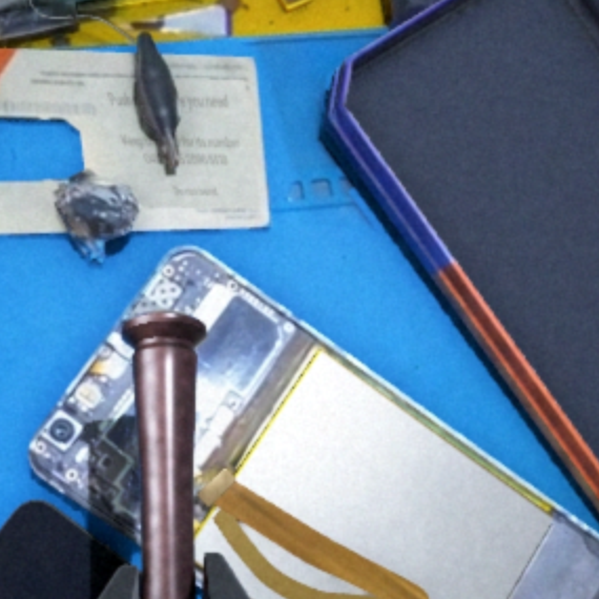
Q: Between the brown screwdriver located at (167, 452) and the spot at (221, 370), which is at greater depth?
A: The spot at (221, 370) is the more distant one.
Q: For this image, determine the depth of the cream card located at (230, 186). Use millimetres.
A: The cream card located at (230, 186) sits about 192 millimetres away.
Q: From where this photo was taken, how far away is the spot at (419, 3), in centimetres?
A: Approximately 22.5 centimetres.
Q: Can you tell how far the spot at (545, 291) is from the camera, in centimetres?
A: I'd estimate 21.0 centimetres.
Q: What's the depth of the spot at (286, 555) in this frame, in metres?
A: 0.163 metres, roughly.
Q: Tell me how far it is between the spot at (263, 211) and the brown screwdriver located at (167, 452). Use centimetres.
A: ~10.2 centimetres
